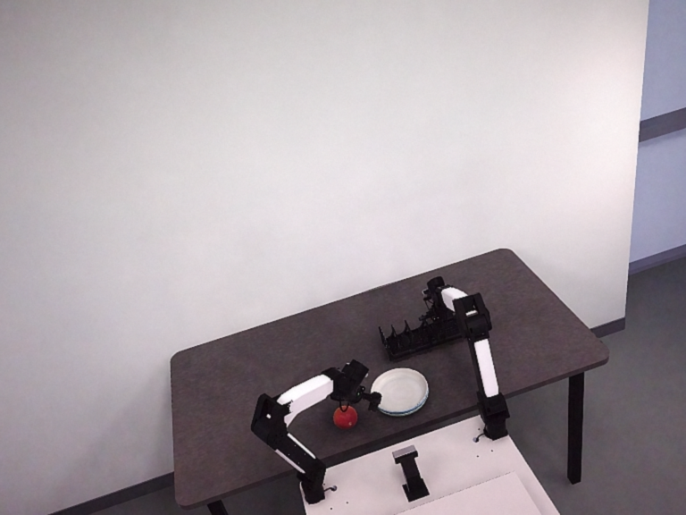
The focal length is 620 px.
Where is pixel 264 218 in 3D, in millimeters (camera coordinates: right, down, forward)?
(-302, -150, 2394)

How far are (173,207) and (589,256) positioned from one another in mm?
1910

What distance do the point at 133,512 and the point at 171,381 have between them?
875 mm

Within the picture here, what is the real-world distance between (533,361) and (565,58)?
1.16m

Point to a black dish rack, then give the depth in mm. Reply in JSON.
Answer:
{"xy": [448, 333], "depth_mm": 2313}

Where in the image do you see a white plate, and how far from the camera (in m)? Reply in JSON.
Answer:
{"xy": [409, 385], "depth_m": 2.159}

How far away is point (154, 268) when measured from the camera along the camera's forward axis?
7.812 feet

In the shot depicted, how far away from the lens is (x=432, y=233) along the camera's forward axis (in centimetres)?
263.4

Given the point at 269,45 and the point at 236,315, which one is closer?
the point at 269,45

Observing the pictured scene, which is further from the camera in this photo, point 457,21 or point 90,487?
point 90,487

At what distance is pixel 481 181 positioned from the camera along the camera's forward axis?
2.57 meters

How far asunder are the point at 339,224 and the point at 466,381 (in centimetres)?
79.2

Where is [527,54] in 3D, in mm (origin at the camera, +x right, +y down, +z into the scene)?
(695, -762, 2334)

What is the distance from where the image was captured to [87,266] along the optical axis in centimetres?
230.7

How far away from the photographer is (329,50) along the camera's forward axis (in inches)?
84.07

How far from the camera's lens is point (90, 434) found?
270.2 centimetres

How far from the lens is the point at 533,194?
8.749ft

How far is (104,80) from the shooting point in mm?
2000

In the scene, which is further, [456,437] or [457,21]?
[457,21]
